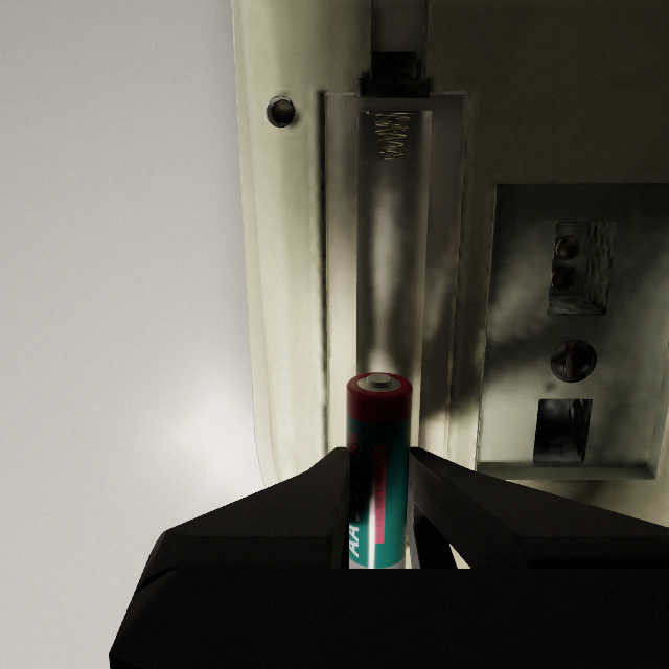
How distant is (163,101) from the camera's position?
164mm

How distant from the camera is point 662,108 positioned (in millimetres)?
129

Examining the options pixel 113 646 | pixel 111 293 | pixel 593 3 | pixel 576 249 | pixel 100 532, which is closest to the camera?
pixel 113 646

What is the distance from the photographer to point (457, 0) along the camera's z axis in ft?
0.404

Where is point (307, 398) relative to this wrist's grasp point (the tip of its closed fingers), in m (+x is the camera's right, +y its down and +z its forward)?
(-0.016, -0.016, 0.009)

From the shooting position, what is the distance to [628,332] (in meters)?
0.150

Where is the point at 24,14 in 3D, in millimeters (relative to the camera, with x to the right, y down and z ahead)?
(-79, -81, 157)

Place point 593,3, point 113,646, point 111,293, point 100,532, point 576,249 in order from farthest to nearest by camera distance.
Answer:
point 100,532 > point 111,293 > point 576,249 > point 593,3 > point 113,646

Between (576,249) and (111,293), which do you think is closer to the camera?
(576,249)

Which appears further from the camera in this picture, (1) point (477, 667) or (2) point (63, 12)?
(2) point (63, 12)

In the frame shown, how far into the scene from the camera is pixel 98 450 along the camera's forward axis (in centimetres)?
19.7

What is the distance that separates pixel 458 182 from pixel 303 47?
0.043 m

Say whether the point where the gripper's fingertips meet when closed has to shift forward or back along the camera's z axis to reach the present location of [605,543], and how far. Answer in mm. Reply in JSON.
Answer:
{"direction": "back", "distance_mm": 77}

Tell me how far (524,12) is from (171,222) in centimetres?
10.3

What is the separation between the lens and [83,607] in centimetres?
21.7

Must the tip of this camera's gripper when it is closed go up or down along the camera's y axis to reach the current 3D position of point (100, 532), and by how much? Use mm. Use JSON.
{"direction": "down", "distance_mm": 34}

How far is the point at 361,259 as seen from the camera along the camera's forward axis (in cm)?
15.5

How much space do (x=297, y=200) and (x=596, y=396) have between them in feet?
0.289

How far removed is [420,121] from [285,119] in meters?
0.032

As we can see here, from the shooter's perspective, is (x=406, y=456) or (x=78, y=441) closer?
(x=406, y=456)

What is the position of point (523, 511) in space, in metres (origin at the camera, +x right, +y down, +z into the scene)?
(0.023, 0.022, 0.076)

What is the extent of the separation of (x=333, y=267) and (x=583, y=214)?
0.058 meters

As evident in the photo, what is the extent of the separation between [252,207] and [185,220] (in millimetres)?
38

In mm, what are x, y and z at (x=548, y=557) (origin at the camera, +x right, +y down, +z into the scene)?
(21, 22, 62)

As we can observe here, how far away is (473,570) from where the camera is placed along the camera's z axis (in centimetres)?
6.0

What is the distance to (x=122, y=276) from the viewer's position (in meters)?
0.179

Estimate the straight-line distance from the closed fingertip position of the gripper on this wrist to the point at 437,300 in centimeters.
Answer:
4.2
